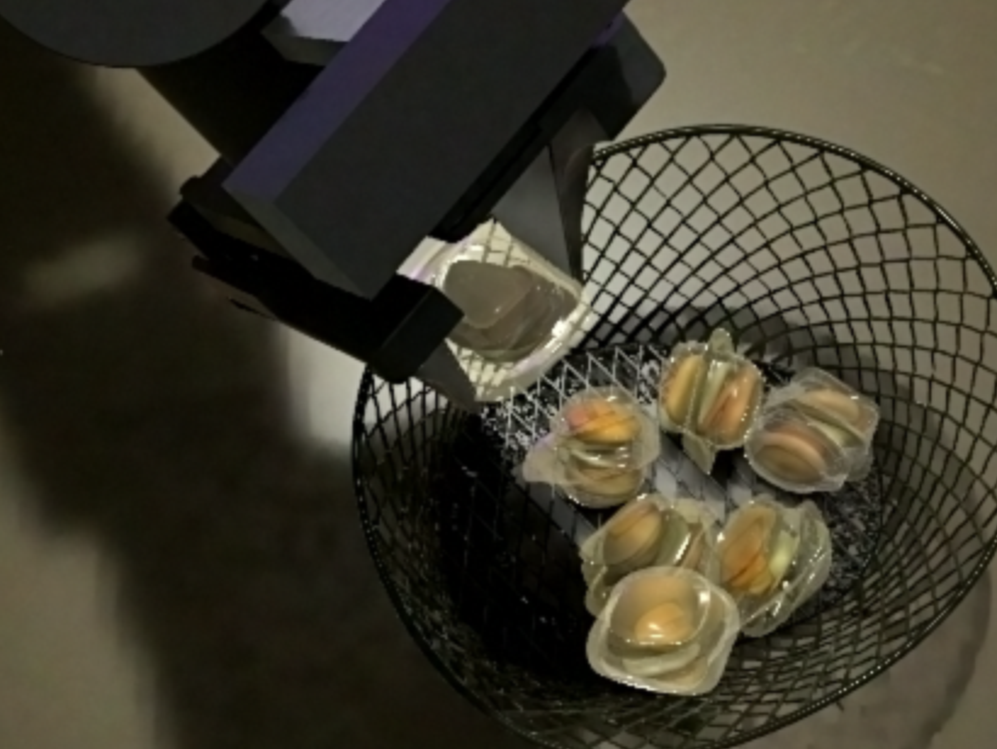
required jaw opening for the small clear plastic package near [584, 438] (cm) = 3.7
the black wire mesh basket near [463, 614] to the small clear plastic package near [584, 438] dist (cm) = 7.4
